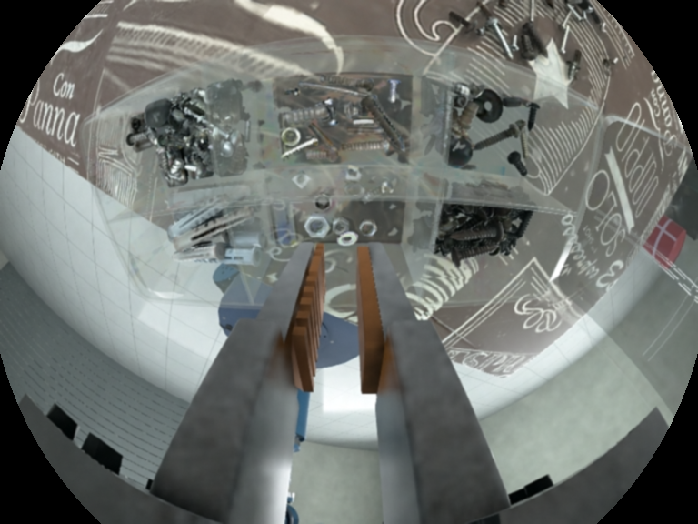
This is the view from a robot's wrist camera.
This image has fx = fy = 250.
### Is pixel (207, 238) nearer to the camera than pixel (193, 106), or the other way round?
pixel (193, 106)

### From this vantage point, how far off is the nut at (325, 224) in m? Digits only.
0.10

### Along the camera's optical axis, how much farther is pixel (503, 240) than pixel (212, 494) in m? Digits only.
0.09

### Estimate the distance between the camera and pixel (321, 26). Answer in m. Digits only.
0.06

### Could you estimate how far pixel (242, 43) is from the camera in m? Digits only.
0.06

